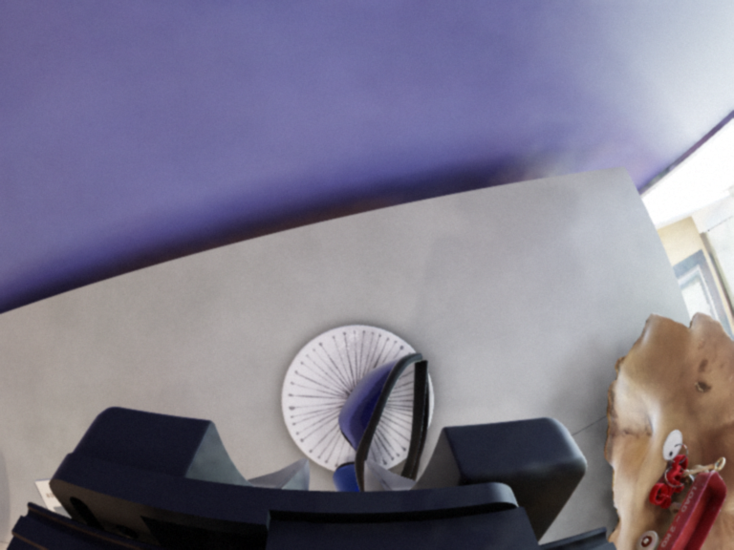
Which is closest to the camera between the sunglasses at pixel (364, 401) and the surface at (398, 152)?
sunglasses at pixel (364, 401)

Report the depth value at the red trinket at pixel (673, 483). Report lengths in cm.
22.6

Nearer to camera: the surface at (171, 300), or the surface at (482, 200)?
surface at (171, 300)

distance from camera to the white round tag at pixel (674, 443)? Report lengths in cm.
23.7

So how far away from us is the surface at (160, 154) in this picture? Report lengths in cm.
19.5

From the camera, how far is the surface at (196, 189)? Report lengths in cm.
24.2

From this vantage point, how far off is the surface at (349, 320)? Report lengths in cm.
26.7

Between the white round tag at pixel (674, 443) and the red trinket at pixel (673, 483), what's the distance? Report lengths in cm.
4.1

